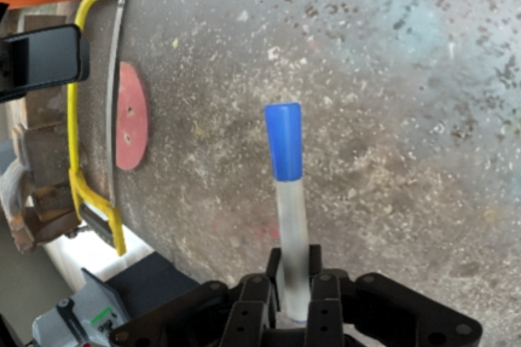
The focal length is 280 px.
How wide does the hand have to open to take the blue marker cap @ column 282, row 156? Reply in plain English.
Around 1.6 centimeters, I'd say.
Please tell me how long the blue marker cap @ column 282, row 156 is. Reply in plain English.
My estimate is 3.7 centimeters.
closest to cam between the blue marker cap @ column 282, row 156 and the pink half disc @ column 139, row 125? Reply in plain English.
It's the blue marker cap.
